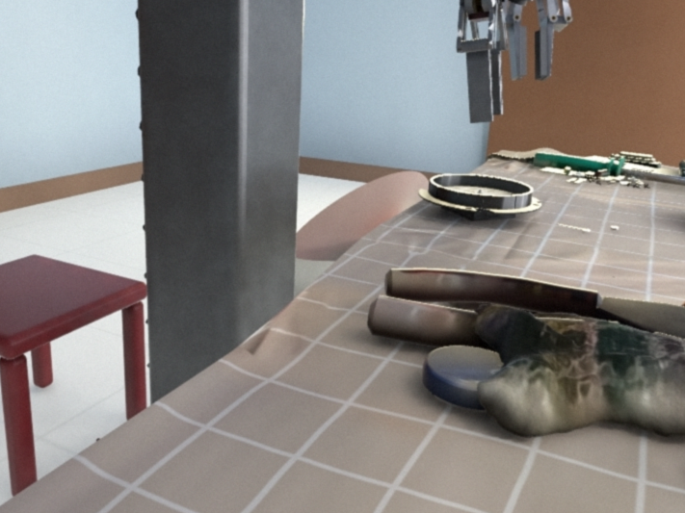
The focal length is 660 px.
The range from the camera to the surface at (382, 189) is 152.4 centimeters.
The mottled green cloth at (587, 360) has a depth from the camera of 34.0 centimeters.
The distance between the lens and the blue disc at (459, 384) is 31.9 centimeters.
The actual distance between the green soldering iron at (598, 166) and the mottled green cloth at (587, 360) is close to 66.8 centimeters.
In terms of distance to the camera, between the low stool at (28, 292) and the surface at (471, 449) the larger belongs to the low stool at (28, 292).
